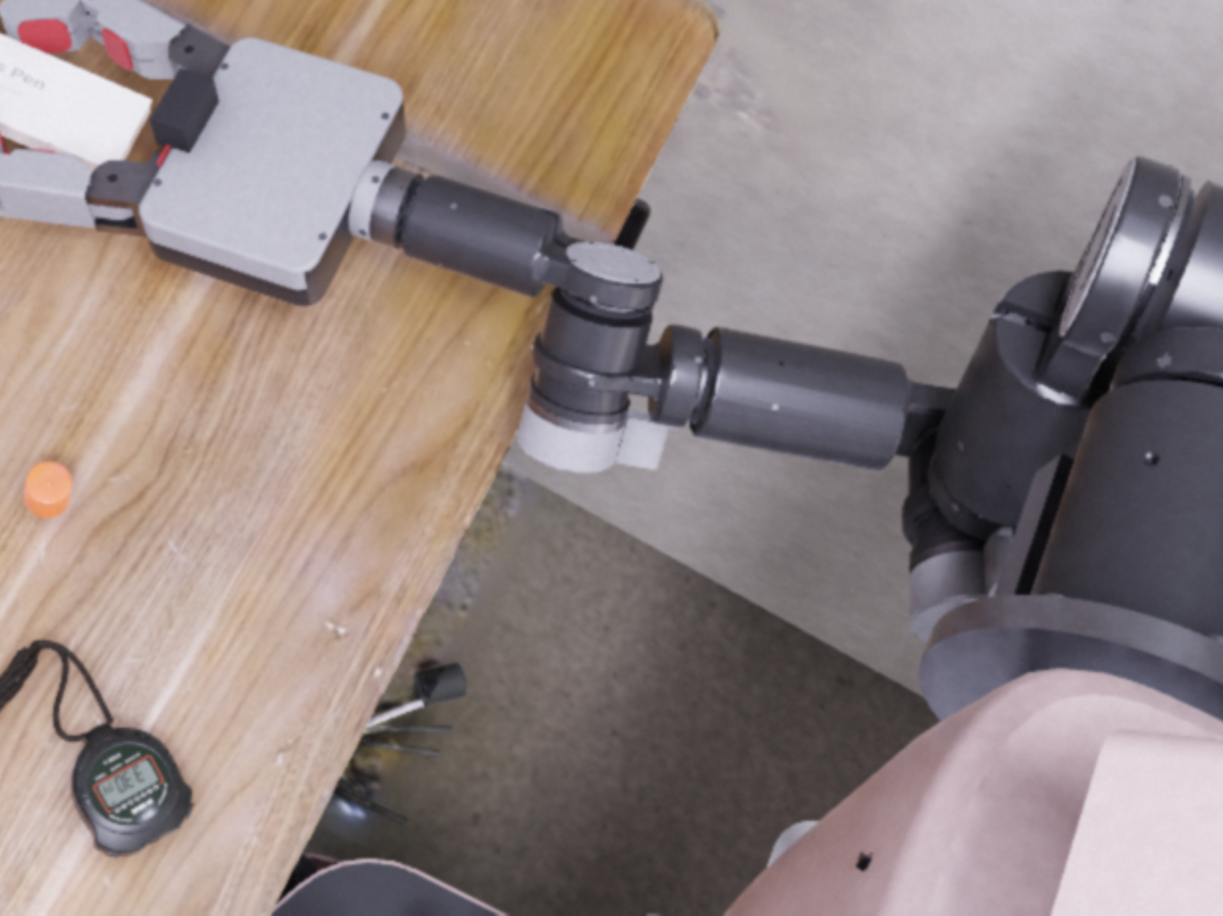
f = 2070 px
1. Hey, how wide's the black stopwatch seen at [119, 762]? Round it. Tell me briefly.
My estimate is 6 cm.
